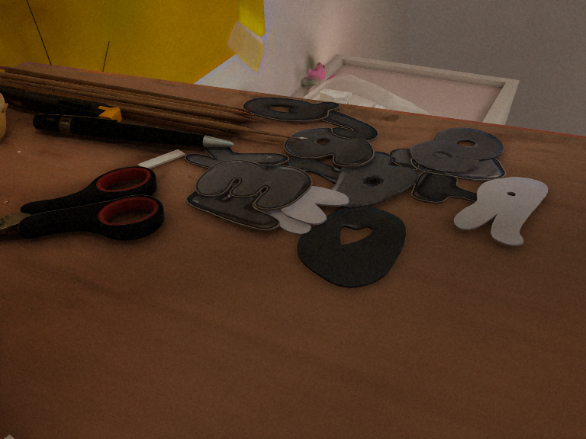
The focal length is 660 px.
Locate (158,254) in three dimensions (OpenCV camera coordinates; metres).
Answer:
(-0.069, 0.018, 0.338)

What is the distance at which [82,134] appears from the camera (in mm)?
449

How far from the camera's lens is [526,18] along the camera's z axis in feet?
5.870

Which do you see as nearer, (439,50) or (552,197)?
(552,197)

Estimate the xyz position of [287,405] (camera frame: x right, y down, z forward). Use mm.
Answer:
(-2, 72, 254)

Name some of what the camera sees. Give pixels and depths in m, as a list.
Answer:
- grey letter stencil (358, 185): 0.385 m
- black pen (163, 134): 0.432 m

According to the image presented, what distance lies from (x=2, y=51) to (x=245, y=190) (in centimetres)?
38.5

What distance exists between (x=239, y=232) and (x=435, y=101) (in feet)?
3.245

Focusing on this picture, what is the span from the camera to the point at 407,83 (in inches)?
52.91

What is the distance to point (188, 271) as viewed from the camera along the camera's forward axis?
12.83 inches

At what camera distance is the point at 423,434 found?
0.793ft

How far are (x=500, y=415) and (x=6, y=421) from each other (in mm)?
187

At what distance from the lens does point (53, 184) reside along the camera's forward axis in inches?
15.82

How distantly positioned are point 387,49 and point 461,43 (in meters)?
0.243

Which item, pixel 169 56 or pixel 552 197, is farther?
pixel 169 56

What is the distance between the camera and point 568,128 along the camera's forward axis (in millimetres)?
1891

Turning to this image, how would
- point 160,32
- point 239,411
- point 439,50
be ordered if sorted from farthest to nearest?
1. point 439,50
2. point 160,32
3. point 239,411

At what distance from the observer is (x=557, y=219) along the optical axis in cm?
35.4
